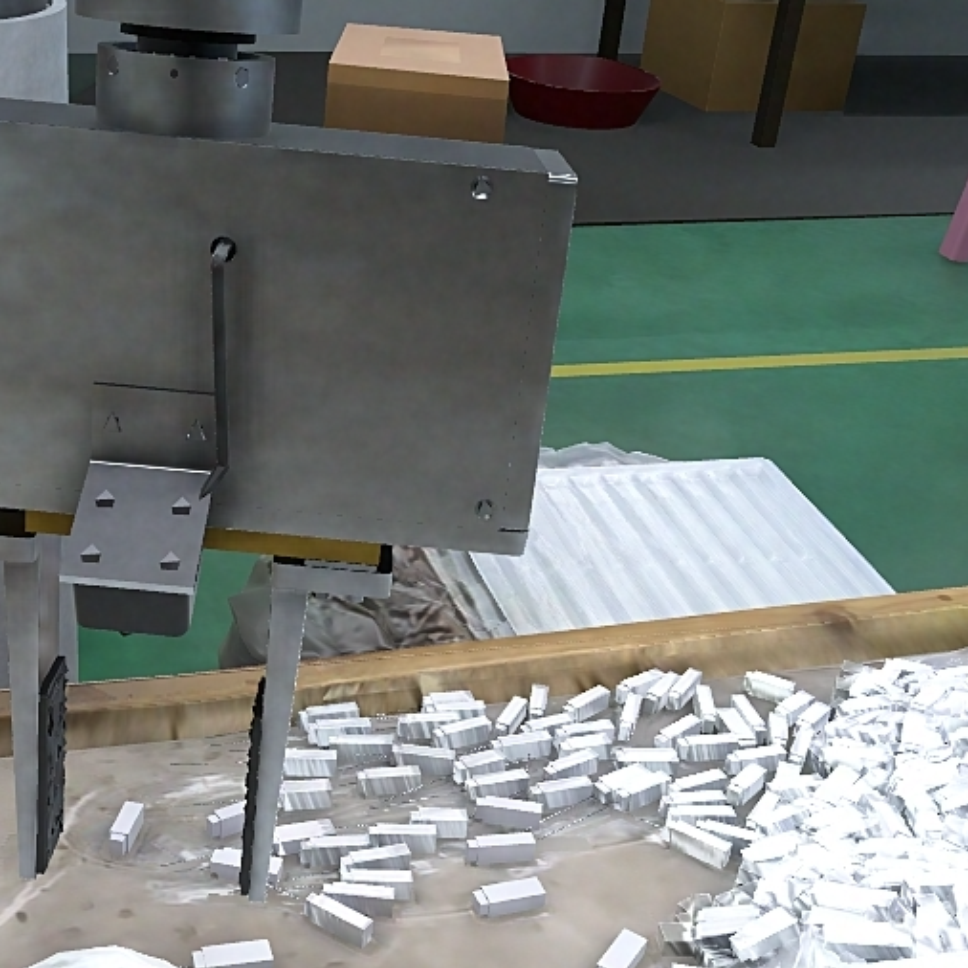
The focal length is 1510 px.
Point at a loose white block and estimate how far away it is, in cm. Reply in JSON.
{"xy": [370, 905], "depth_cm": 55.6}
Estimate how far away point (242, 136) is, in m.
0.31
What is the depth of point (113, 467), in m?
0.33
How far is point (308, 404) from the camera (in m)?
0.32
